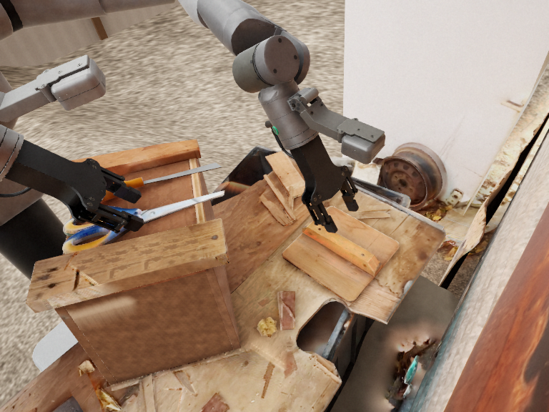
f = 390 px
From the camera, how far is the wooden box near x=148, y=293? Measure in centimeters. A rough figure will do. 45
How far away does the reddish rectangular scrap near x=285, y=321 sit from the point where this was shot? Measure in centimeters. A rough figure will do. 61
From where this photo was taken, how far away is the small yellow scrap near x=263, y=328? Measure in centimeters. A rough figure will do. 61
Camera distance of point x=256, y=11? Measure in centimeters. A rough figure will do. 54
